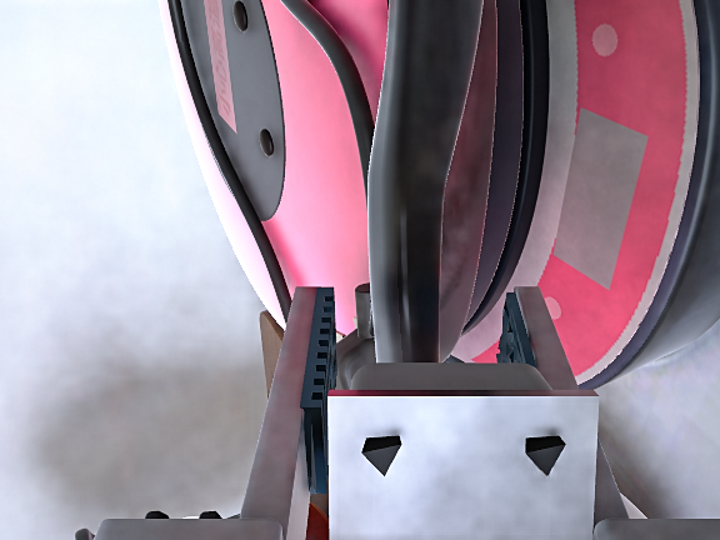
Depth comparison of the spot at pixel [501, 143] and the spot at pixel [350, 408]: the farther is the spot at pixel [501, 143].
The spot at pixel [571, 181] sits 231 mm from the camera.
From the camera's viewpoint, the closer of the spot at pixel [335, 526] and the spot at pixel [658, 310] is the spot at pixel [335, 526].
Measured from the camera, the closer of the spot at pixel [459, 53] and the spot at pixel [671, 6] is the spot at pixel [459, 53].
